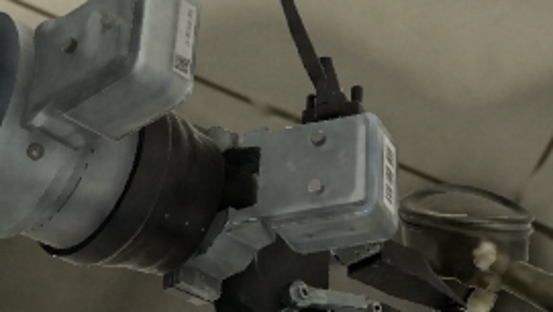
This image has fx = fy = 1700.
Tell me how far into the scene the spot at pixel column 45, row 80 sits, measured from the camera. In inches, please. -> 21.8 inches.
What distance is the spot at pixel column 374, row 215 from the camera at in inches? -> 23.4 inches.
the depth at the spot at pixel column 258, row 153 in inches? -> 24.8 inches.
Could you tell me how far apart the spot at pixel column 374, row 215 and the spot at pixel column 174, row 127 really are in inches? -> 3.1 inches.
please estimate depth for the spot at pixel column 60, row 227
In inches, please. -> 23.3 inches.
